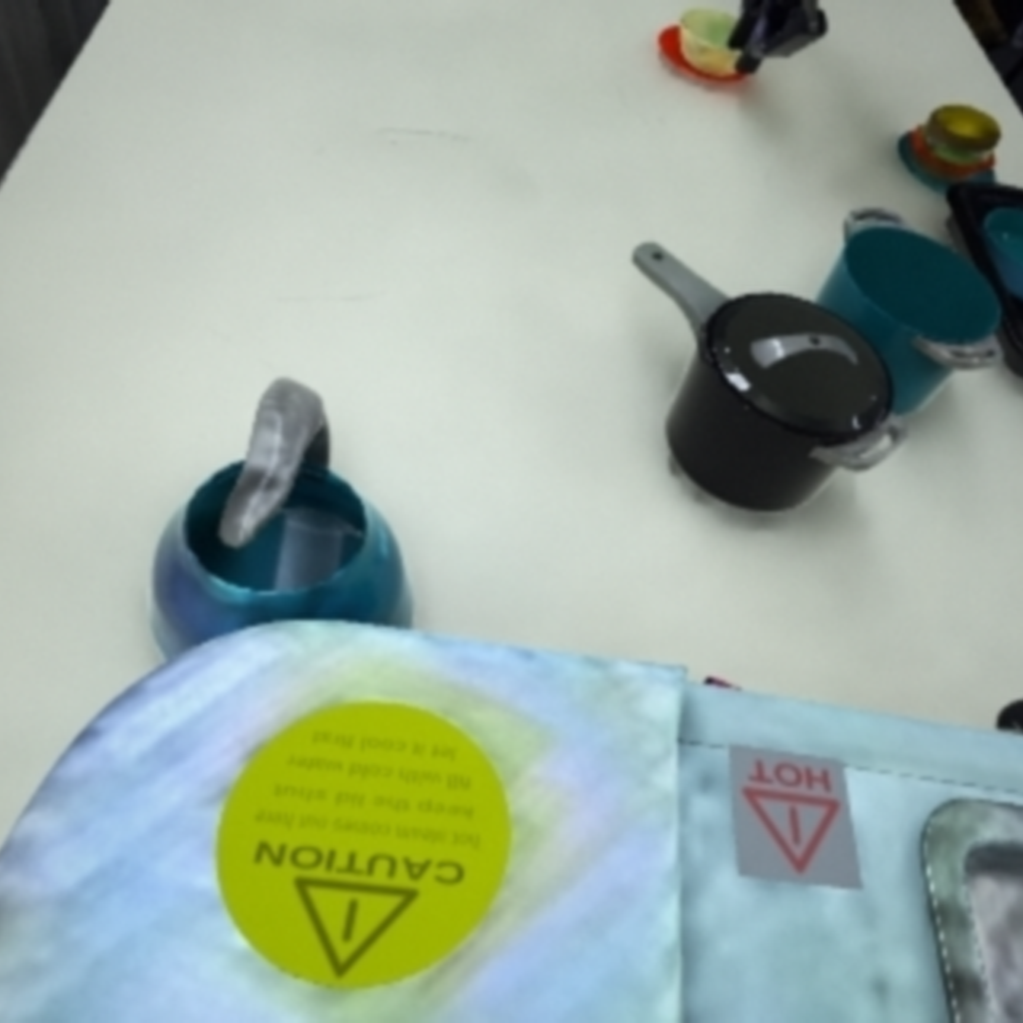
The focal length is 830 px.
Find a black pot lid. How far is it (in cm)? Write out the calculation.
Pixel: (845, 398)
Edges: (710, 322), (890, 412)
Span in pixels = √((890 − 710)² + (412 − 322)²) = 201 px
True span ≈ 11.2 cm
Distance from the camera = focal length × true span / span in pixels = 830 × 11.2 / 201 = 46.2 cm
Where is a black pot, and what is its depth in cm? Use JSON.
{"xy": [736, 465], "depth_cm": 47.6}
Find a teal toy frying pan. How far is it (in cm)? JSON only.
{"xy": [1021, 257], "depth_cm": 74.8}
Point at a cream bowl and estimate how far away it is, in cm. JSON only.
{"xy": [708, 55], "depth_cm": 79.3}
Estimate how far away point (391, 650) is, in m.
0.19
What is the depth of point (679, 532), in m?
0.50
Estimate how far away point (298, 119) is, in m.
0.64
